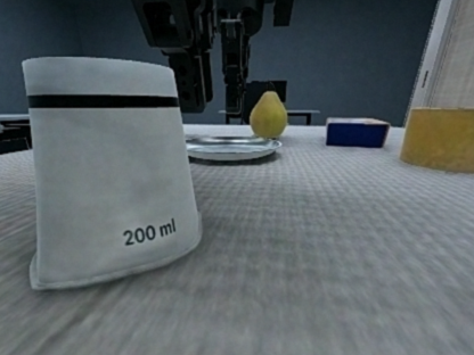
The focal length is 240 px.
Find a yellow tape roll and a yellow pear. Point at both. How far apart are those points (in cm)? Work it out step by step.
Yellow tape roll: pixel (446, 132), depth ≈ 22.4 cm
Yellow pear: pixel (261, 121), depth ≈ 43.8 cm
Difference across the image ≈ 16.9 cm
Depth difference = 43.8 − 22.4 = 21.4 cm
Distance = √(difference across the image² + depth difference²) = √(16.9² + 21.4²) = 27.3 cm
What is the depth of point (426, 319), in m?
0.072
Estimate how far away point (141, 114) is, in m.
0.080
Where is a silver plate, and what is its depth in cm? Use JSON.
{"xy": [218, 145], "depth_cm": 36.4}
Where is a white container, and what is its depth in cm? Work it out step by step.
Location: (96, 145)
Opposite edges: (109, 59), (117, 279)
Size in the image = √((117 − 109)² + (279 − 59)²) = 220 px
Physical size ≈ 7.3 cm
Distance from the camera = focal length × physical size / size in the image = 240 × 7.3 / 220 = 8.0 cm
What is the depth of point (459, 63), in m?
0.532
